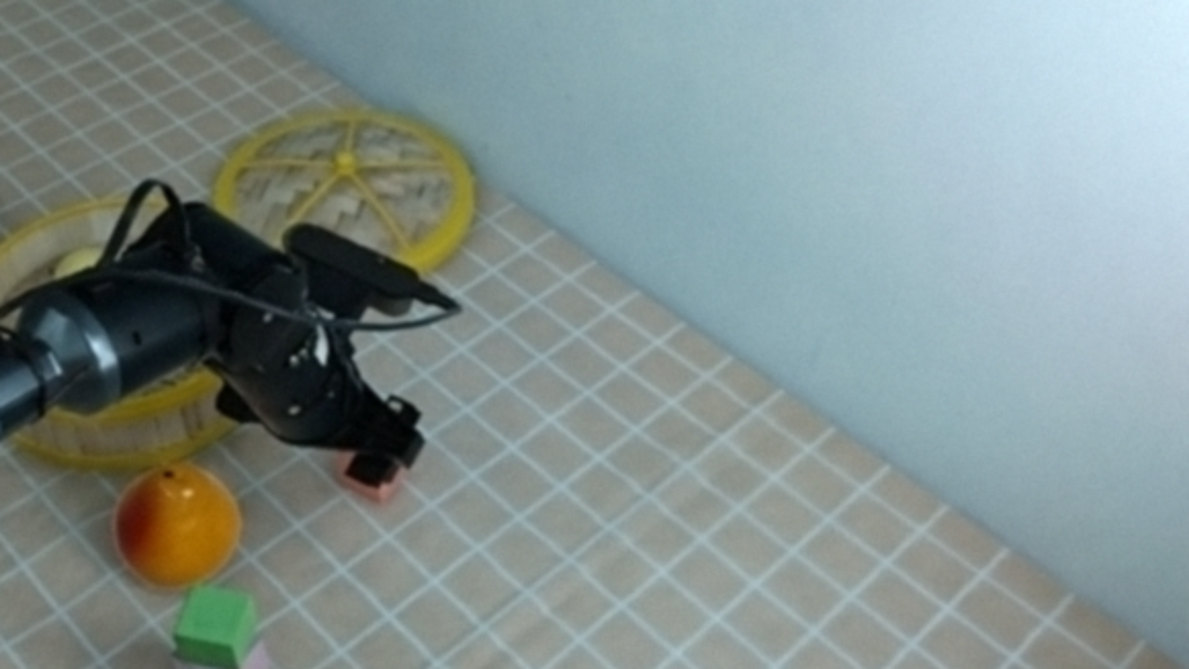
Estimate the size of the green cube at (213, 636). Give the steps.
Actual size ≈ 4.4 cm
Opposite edges: (207, 666), (223, 589)
Size in the image = √((223 - 207)² + (666 - 589)²) = 79 px
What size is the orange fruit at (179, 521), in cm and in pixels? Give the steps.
Actual size ≈ 7.9 cm
Opposite edges: (131, 570), (220, 480)
Size in the image = √((220 - 131)² + (570 - 480)²) = 127 px
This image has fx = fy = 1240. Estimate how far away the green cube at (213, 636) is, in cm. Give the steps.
Distance from the camera = focal length · actual size / size in the image = 1240 · 4.4 / 79 = 69.1 cm
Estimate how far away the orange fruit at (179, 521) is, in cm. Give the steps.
Distance from the camera = focal length · actual size / size in the image = 1240 · 7.9 / 127 = 77.1 cm
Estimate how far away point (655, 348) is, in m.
0.951
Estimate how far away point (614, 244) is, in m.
0.991
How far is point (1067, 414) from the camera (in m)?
0.745
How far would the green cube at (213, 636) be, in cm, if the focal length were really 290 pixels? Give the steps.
Distance from the camera = focal length · actual size / size in the image = 290 · 4.4 / 79 = 16.2 cm
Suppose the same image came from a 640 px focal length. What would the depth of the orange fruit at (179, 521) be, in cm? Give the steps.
Distance from the camera = focal length · actual size / size in the image = 640 · 7.9 / 127 = 39.8 cm
